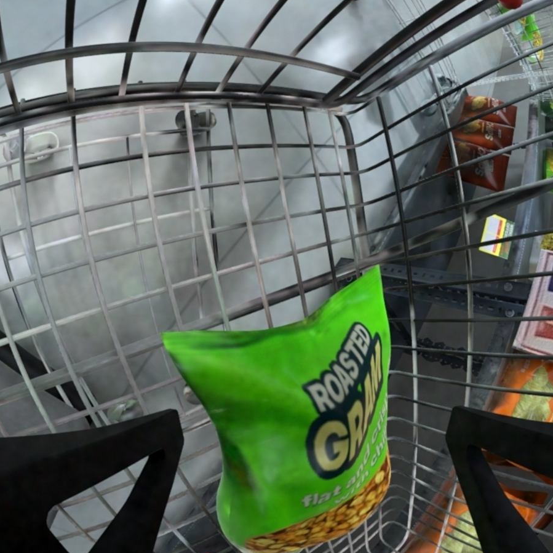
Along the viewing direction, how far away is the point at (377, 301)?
182 mm

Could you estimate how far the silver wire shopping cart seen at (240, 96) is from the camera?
142 mm

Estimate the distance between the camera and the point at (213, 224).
468 mm

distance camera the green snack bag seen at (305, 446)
109 mm

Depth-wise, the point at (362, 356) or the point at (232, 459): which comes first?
The point at (232, 459)

